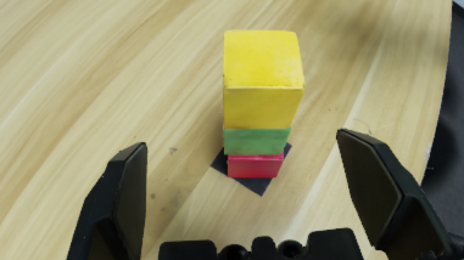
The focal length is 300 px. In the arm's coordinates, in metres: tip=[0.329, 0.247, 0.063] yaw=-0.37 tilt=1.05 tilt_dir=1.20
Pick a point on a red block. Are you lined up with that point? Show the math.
Red block: pixel (261, 162)
Spot straight below the gripper: (239, 203)
Error right in the picture ≈ 0.015 m
Error up in the picture ≈ 0.020 m
Picture right, in the arm's axes = (cos(yaw), sin(yaw)) = (cos(-0.37), sin(-0.37)) = (0.932, -0.362)
Picture up, in the arm's axes = (-sin(yaw), cos(yaw)) = (0.362, 0.932)
Move = error right × picture right + error up × picture up = 0.015 × (0.932, -0.362) + 0.020 × (0.362, 0.932) = (0.021, 0.013) m
Goal = tip + move = (0.329, 0.247) + (0.021, 0.013) = (0.350, 0.260) m
Distance to move = √(0.021² + 0.013²) = 0.025 m
Lined up (within 0.02 m)? 0.025 ≥ 0.02, so no
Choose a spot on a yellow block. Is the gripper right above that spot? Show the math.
Yellow block: pixel (268, 71)
Spot straight below the gripper: (239, 203)
Error right in the picture ≈ 0.011 m
Error up in the picture ≈ 0.032 m
Picture right, in the arm's axes = (cos(yaw), sin(yaw)) = (cos(-0.37), sin(-0.37)) = (0.932, -0.362)
Picture up, in the arm's axes = (-sin(yaw), cos(yaw)) = (0.362, 0.932)
Move = error right × picture right + error up × picture up = 0.011 × (0.932, -0.362) + 0.032 × (0.362, 0.932) = (0.022, 0.026) m
Goal = tip + move = (0.329, 0.247) + (0.022, 0.026) = (0.351, 0.273) m
Distance to move = √(0.022² + 0.026²) = 0.034 m
Lined up (within 0.02 m)? 0.034 ≥ 0.02, so no
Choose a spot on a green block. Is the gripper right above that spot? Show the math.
Green block: pixel (272, 141)
Spot straight below the gripper: (239, 203)
Error right in the picture ≈ 0.019 m
Error up in the picture ≈ 0.022 m
Picture right, in the arm's axes = (cos(yaw), sin(yaw)) = (cos(-0.37), sin(-0.37)) = (0.932, -0.362)
Picture up, in the arm's axes = (-sin(yaw), cos(yaw)) = (0.362, 0.932)
Move = error right × picture right + error up × picture up = 0.019 × (0.932, -0.362) + 0.022 × (0.362, 0.932) = (0.026, 0.014) m
Goal = tip + move = (0.329, 0.247) + (0.026, 0.014) = (0.355, 0.261) m
Distance to move = √(0.026² + 0.014²) = 0.030 m
Lined up (within 0.02 m)? 0.030 ≥ 0.02, so no
